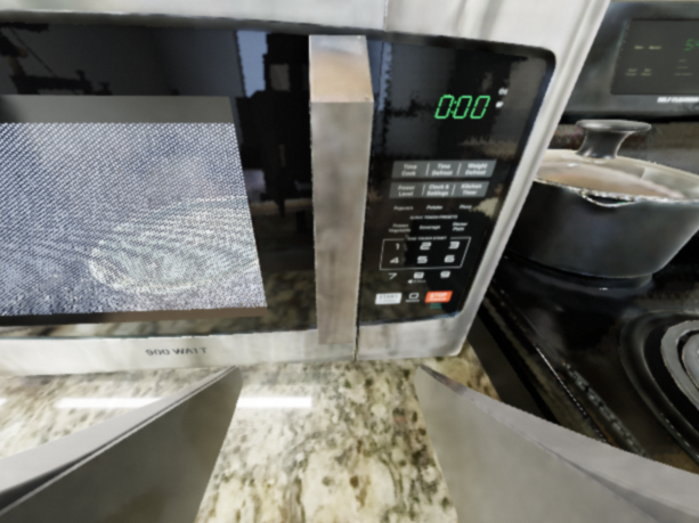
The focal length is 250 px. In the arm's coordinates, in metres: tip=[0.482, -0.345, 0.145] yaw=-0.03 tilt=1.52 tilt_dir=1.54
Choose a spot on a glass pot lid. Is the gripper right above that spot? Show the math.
Glass pot lid: at (650, 184)
Going straight down, the gripper lands at: (329, 486)
Error right in the image ≈ 0.297 m
Error up in the image ≈ 0.170 m
Image right, in the arm's axes = (cos(yaw), sin(yaw)) = (cos(-0.03), sin(-0.03)) = (1.000, -0.030)
Image up, in the arm's axes = (-sin(yaw), cos(yaw)) = (0.030, 1.000)
Move = error right × image right + error up × image up = 0.297 × (1.000, -0.030) + 0.170 × (0.030, 1.000) = (0.302, 0.161) m
New position = tip + move = (0.482, -0.345) + (0.302, 0.161) = (0.784, -0.184) m
Distance to move = √(0.302² + 0.161²) = 0.342 m
Lined up (within 0.02 m)? 0.342 ≥ 0.02, so no
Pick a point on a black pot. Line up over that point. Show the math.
Black pot: at (582, 228)
Going straight down, the gripper lands at: (329, 486)
Error right in the image ≈ 0.246 m
Error up in the image ≈ 0.159 m
Image right, in the arm's axes = (cos(yaw), sin(yaw)) = (cos(-0.03), sin(-0.03)) = (1.000, -0.030)
Image up, in the arm's axes = (-sin(yaw), cos(yaw)) = (0.030, 1.000)
Move = error right × image right + error up × image up = 0.246 × (1.000, -0.030) + 0.159 × (0.030, 1.000) = (0.251, 0.152) m
New position = tip + move = (0.482, -0.345) + (0.251, 0.152) = (0.733, -0.193) m
Distance to move = √(0.251² + 0.152²) = 0.293 m
Lined up before the move (within 0.02 m)? 0.293 ≥ 0.02, so no
